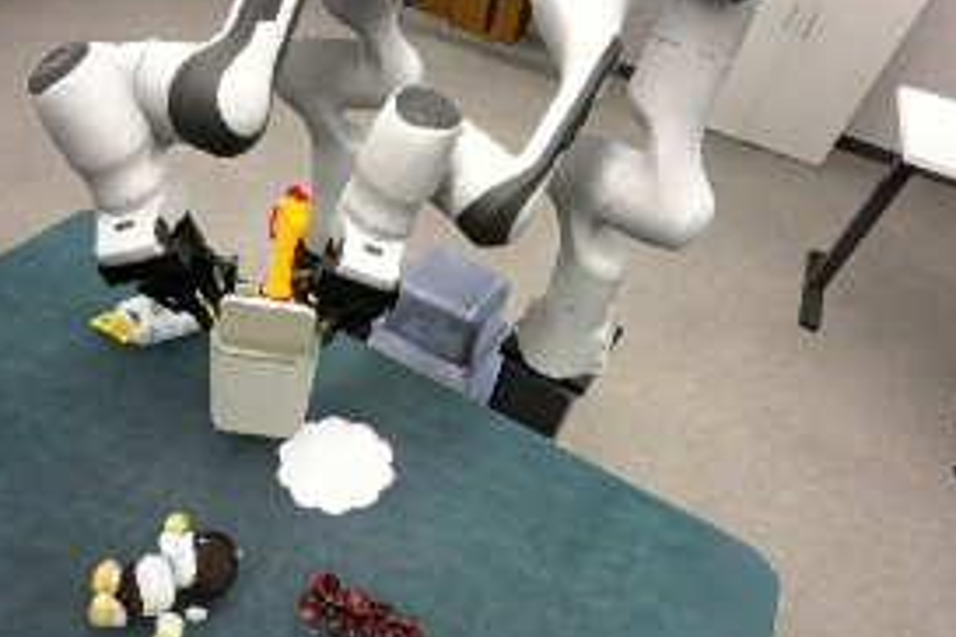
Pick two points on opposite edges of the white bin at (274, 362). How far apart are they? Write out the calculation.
Real size ≈ 13.2 cm
Opposite edges: (210, 351), (315, 372)
Size in the image = √((315 − 210)² + (372 − 351)²) = 107 px
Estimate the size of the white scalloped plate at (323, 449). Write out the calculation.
Real size ≈ 15.3 cm
Opposite edges: (284, 465), (388, 465)
Size in the image = 388 − 284 = 104 px
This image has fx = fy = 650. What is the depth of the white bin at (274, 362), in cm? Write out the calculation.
Distance from the camera = focal length × real size ÷ size in the image = 650 × 13.2 ÷ 107 = 80.2 cm
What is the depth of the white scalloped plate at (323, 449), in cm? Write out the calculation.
Distance from the camera = focal length × real size ÷ size in the image = 650 × 15.3 ÷ 104 = 95.6 cm
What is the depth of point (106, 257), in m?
0.66
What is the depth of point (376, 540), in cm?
90.0
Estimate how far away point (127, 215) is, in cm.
66.9
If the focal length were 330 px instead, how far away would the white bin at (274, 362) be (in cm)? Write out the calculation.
Distance from the camera = focal length × real size ÷ size in the image = 330 × 13.2 ÷ 107 = 40.7 cm
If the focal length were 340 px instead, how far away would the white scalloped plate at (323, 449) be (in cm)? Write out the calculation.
Distance from the camera = focal length × real size ÷ size in the image = 340 × 15.3 ÷ 104 = 50.0 cm
